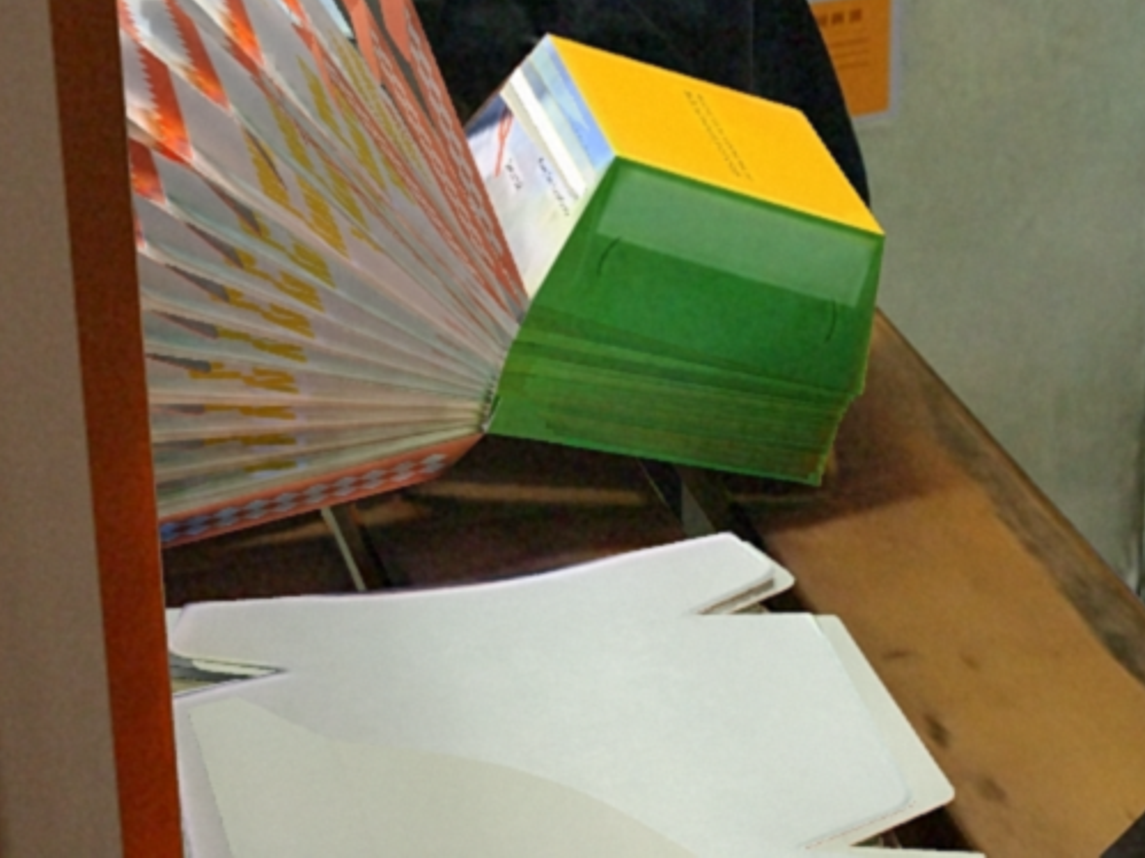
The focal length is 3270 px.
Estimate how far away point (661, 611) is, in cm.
88.1
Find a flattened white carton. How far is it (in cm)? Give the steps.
Position in the image: (785, 753)
Edge pixels: (181, 695), (858, 695)
Size in the image = 858 − 181 = 677 px
True size ≈ 17.5 cm
Distance from the camera = focal length × true size ÷ size in the image = 3270 × 17.5 ÷ 677 = 84.5 cm
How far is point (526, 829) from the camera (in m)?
0.789
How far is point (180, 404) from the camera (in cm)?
91.7
